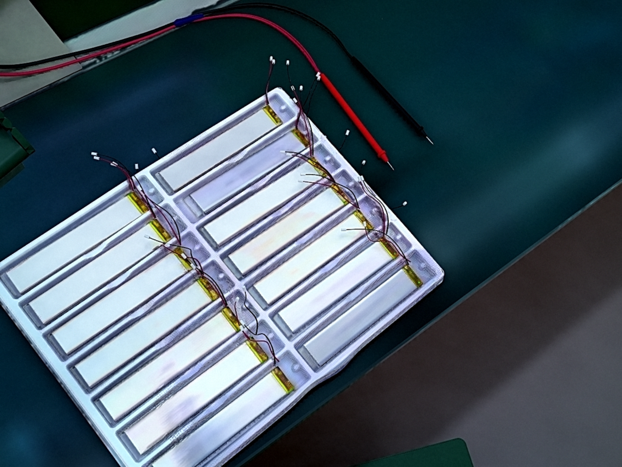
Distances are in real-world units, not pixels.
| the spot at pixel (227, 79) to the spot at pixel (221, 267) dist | 21 cm |
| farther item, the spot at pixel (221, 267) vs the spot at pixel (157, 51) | the spot at pixel (157, 51) |
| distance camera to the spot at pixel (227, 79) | 77 cm |
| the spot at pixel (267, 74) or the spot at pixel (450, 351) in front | the spot at pixel (267, 74) |
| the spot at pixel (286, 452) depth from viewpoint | 137 cm |
